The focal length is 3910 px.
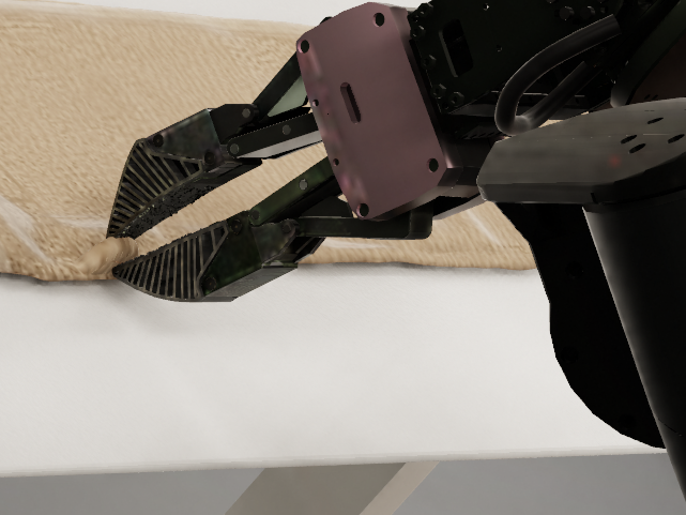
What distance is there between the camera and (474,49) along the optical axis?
56.67 inches

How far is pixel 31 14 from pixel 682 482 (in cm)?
62.3

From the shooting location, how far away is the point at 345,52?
1.493m

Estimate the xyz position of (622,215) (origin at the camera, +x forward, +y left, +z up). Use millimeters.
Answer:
(1145, -82, 12)

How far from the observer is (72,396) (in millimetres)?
1499

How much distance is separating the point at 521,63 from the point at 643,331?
0.287 meters

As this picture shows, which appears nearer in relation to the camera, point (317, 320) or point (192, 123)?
point (192, 123)

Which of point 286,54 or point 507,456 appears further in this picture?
point 286,54

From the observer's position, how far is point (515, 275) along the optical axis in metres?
1.880

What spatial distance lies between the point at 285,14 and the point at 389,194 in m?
0.468

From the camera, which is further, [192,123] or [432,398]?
[432,398]

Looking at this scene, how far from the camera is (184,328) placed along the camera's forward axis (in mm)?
1606

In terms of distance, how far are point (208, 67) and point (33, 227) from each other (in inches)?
10.42

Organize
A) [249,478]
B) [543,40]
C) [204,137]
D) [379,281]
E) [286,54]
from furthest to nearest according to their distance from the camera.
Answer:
[249,478] → [286,54] → [379,281] → [204,137] → [543,40]

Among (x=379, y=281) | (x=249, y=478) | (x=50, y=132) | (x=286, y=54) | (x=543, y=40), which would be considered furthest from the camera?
(x=249, y=478)

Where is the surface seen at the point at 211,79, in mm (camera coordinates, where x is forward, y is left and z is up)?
(1804, 61, 82)

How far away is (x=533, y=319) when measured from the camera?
185.4 centimetres

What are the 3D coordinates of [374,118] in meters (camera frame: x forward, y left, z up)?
(1.487, -0.012, 0.053)

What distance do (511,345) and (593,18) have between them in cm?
42.1

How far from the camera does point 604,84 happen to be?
59.60 inches

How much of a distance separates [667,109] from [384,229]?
32.3 centimetres

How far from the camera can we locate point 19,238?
1.549 m

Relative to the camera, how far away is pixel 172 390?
1557 millimetres
